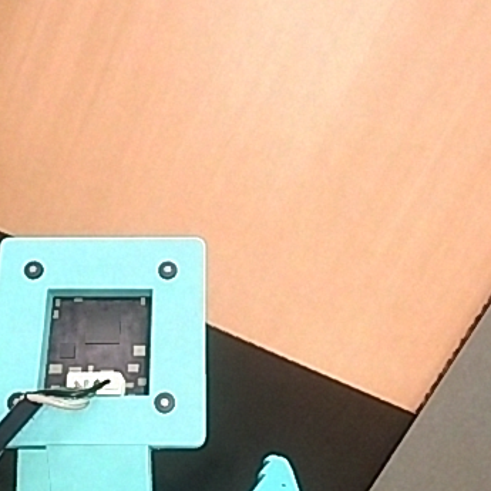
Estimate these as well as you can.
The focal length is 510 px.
Q: Report the horizontal and vertical correction that brings the gripper in line with pixel (326, 66). Report lengths in metres. Format: JSON Positive means left and up.
A: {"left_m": -0.064, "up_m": 0.137}
Q: How far from the camera would you say pixel (326, 66) is? Report lengths in metres. Format: JSON
A: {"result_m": 0.206}
